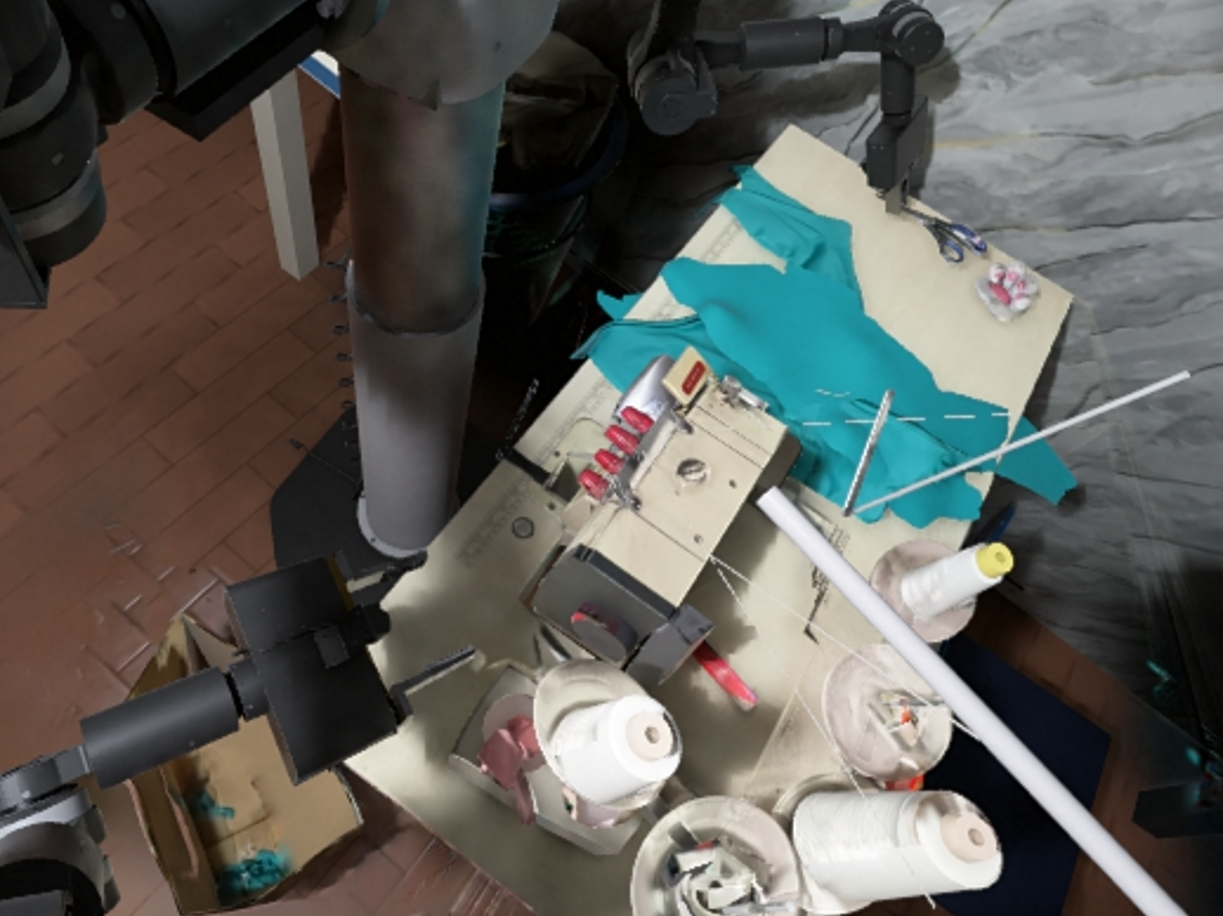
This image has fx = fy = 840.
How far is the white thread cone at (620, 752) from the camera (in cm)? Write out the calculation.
True span ≈ 5.9 cm
Edge pixels: (599, 706), (638, 790)
Span in pixels = √((638 − 599)² + (790 − 706)²) = 93 px
Distance from the camera = focal length × true span / span in pixels = 840 × 5.9 / 93 = 53.3 cm
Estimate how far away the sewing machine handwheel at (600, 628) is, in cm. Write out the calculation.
True span ≈ 6.5 cm
Edge pixels: (576, 614), (632, 647)
Span in pixels = √((632 − 576)² + (647 − 614)²) = 65 px
Distance from the camera = focal length × true span / span in pixels = 840 × 6.5 / 65 = 84.0 cm
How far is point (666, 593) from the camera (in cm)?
77.6
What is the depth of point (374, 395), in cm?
120.4
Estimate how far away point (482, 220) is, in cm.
94.6
